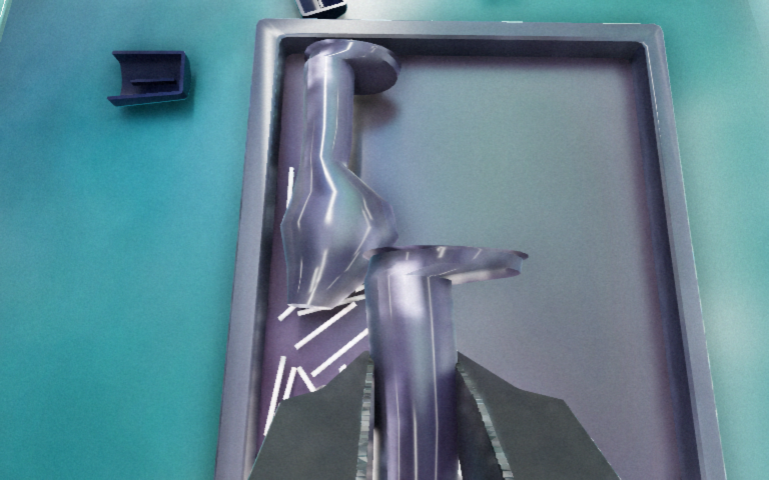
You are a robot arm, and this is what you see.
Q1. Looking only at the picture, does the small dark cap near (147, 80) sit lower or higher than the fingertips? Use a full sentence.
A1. The small dark cap near (147, 80) is higher in the picture.

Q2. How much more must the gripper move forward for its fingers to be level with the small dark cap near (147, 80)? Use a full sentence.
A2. Only counting the approach direction, the small dark cap near (147, 80) is forward of the fingertip plane by 9.4 cm.

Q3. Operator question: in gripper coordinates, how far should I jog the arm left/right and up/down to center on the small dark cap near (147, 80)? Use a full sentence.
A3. The in-plane displacement from the gripper axis to the small dark cap near (147, 80) amounts to 9.7 cm to the left and 7.2 cm up.

